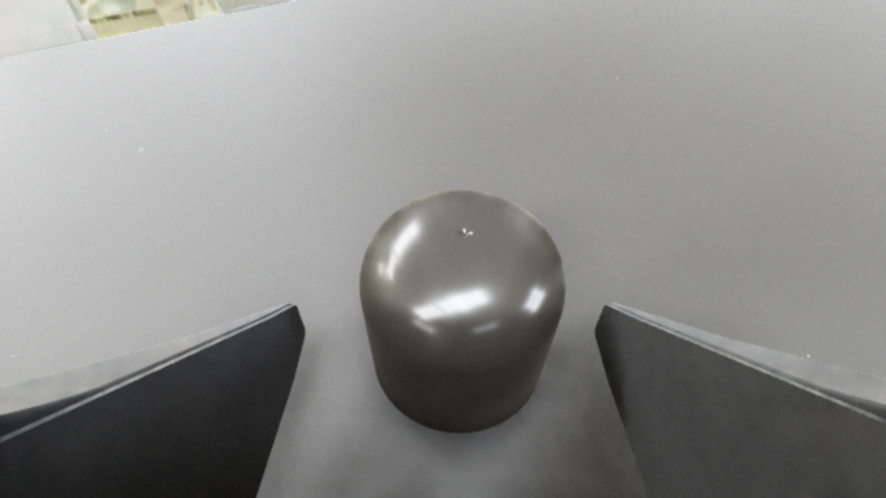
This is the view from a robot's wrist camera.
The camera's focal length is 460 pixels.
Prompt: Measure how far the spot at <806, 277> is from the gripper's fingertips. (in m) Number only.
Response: 0.135

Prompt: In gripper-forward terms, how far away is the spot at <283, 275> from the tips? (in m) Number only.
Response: 0.039

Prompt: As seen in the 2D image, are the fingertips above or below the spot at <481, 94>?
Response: below

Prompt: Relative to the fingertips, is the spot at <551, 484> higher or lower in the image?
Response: lower

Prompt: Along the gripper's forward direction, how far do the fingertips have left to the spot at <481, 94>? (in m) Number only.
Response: 0.156

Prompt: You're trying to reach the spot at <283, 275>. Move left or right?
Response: left

